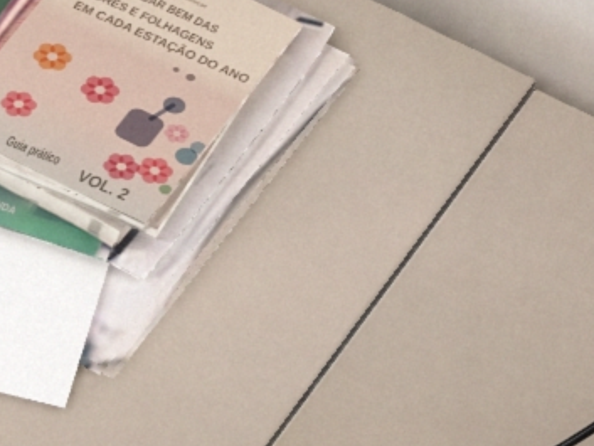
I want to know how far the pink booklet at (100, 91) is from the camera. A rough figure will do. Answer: 2.0 m.
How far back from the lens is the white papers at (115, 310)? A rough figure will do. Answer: 1.9 m.
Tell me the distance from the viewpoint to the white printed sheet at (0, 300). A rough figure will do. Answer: 1.9 m.
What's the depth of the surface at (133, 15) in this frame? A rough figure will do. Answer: 2.0 m.
